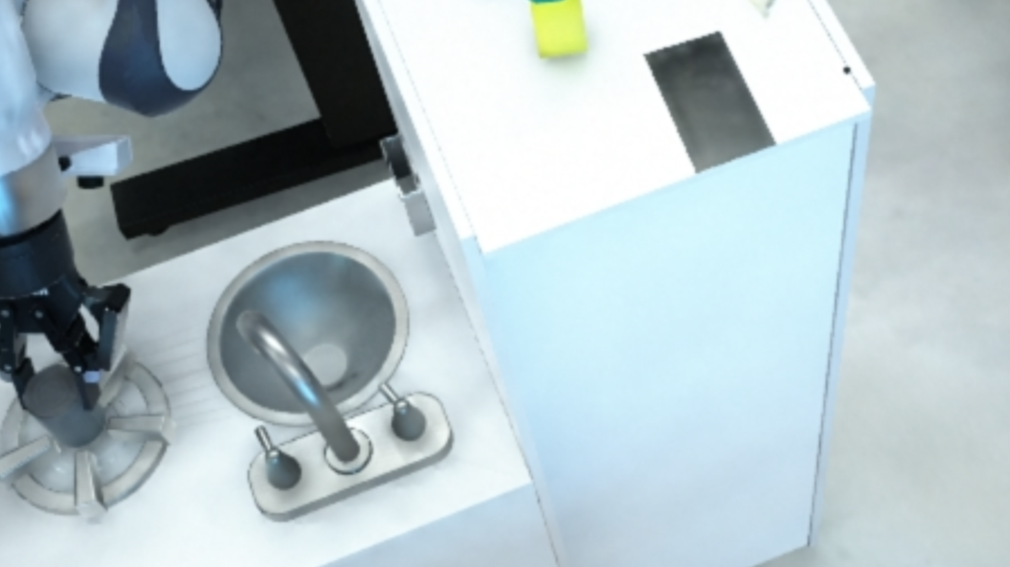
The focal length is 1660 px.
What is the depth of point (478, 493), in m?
1.251
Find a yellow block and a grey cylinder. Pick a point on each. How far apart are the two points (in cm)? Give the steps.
Yellow block: pixel (563, 32), depth ~ 96.4 cm
Grey cylinder: pixel (50, 397), depth ~ 123.4 cm
Difference across the image ~ 45.6 cm
Depth difference = 123.4 - 96.4 = 27.0 cm
Straight-line distance = sqrt(difference across the image**2 + depth difference**2) = sqrt(45.6**2 + 27.0**2) = 53.0 cm
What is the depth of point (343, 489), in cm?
124.4
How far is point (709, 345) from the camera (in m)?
1.178
